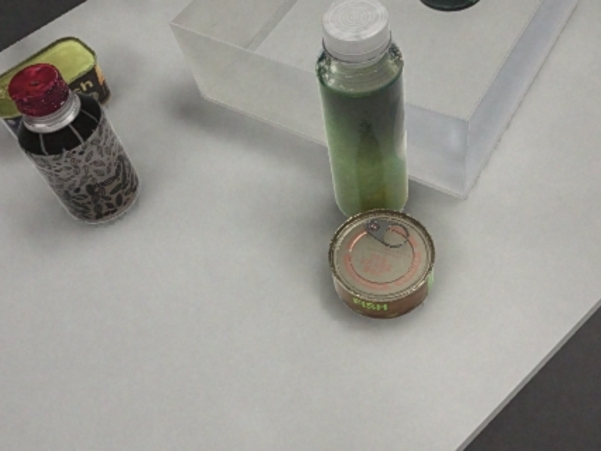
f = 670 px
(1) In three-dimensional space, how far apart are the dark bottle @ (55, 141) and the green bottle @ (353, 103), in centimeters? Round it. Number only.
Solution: 22
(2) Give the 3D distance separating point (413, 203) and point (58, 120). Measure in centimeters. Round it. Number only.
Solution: 27
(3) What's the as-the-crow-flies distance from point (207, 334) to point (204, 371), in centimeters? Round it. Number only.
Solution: 3
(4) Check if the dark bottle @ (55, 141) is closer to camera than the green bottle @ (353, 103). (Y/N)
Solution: N
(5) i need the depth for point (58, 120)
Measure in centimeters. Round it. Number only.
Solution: 48
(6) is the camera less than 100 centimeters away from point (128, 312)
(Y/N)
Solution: Y
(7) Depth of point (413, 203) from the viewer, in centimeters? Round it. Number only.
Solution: 53
